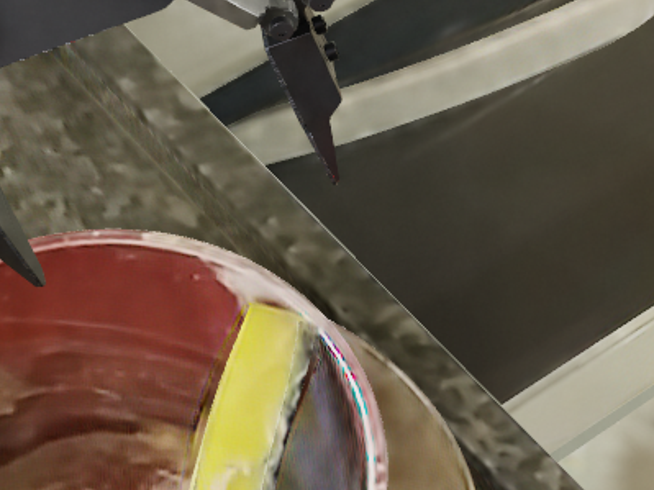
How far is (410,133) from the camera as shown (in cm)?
134.4

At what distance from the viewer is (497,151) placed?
4.638 ft

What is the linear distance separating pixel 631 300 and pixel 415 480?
0.805 meters

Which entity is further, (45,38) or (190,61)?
(190,61)

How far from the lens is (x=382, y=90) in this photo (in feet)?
4.104

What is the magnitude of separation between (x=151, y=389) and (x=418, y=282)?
1.910 feet

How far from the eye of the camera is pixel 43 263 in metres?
0.845

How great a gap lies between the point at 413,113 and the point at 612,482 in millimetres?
723

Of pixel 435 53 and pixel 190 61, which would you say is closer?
pixel 190 61

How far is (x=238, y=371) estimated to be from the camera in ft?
2.690

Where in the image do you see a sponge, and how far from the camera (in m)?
[236,454], 0.797 m

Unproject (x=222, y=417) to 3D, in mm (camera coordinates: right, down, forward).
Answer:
(-32, 53, 807)

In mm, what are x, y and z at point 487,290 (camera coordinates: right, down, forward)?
(92, 26, 1512)

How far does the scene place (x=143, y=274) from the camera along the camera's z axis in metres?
0.853

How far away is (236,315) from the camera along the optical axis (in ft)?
2.792

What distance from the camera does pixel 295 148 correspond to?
4.095 ft

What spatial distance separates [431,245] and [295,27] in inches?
29.49

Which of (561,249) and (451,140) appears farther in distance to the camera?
(561,249)
